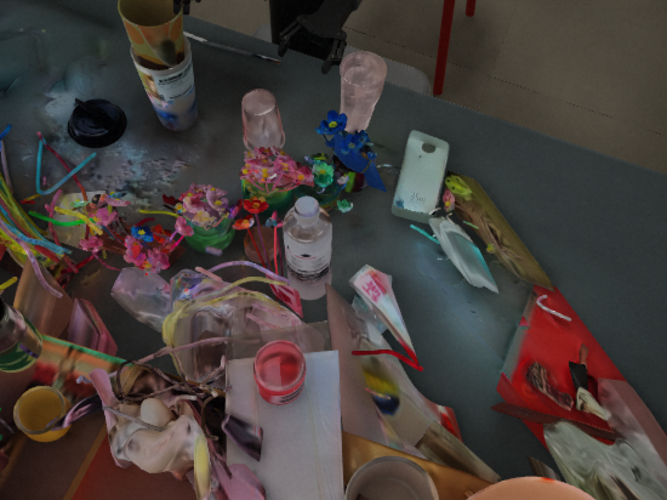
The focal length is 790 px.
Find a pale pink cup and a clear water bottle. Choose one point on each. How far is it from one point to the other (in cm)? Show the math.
Pale pink cup: at (360, 107), depth ≈ 121.0 cm
Clear water bottle: at (313, 245), depth ≈ 98.8 cm
Difference across the image ≈ 20.6 cm
Depth difference = 121.0 - 98.8 = 22.2 cm
Total distance = √(difference across the image² + depth difference²) = √(20.6² + 22.2²) = 30.3 cm
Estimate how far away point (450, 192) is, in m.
1.188
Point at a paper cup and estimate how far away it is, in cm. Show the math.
Pixel: (161, 39)
Edges: (125, 27), (182, 24)
Size in the image = √((182 - 125)² + (27 - 24)²) = 57 px
Real size ≈ 7.6 cm
Distance from the camera = focal length × real size / size in the image = 790 × 7.6 / 57 = 105.3 cm
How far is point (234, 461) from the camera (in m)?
0.864
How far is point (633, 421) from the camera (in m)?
1.061
